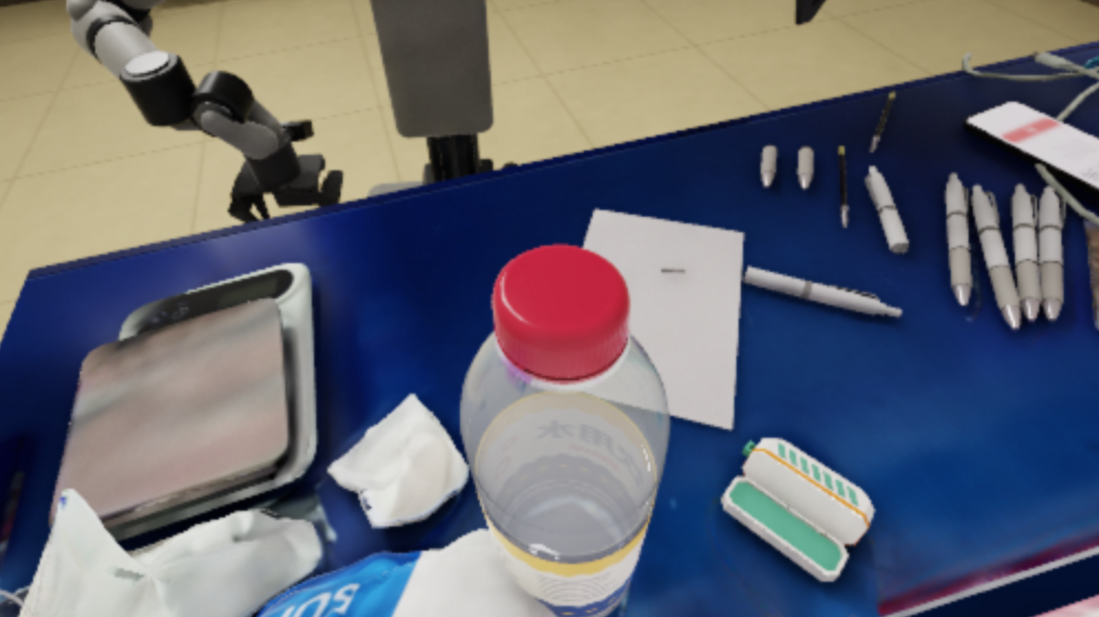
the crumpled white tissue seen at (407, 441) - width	60 millimetres
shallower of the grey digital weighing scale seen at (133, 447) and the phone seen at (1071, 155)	The grey digital weighing scale
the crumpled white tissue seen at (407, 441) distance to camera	335 millimetres
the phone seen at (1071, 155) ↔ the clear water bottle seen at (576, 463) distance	580 millimetres
